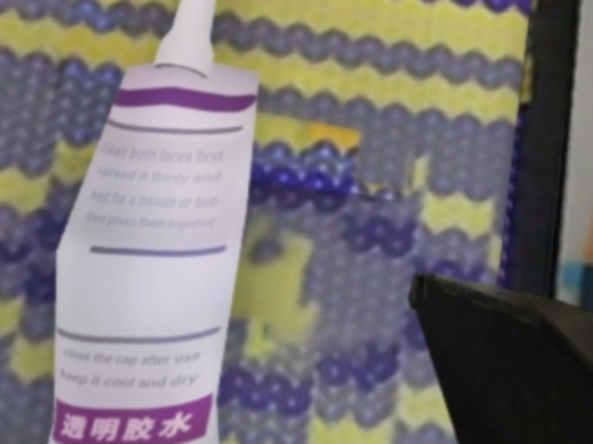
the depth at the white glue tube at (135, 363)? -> Roughly 156 mm from the viewpoint.
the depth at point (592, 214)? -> Roughly 195 mm from the viewpoint.
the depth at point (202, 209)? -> Roughly 163 mm from the viewpoint.
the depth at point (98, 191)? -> Roughly 156 mm from the viewpoint.
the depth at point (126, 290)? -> Roughly 156 mm from the viewpoint.
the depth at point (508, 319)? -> Roughly 85 mm from the viewpoint.
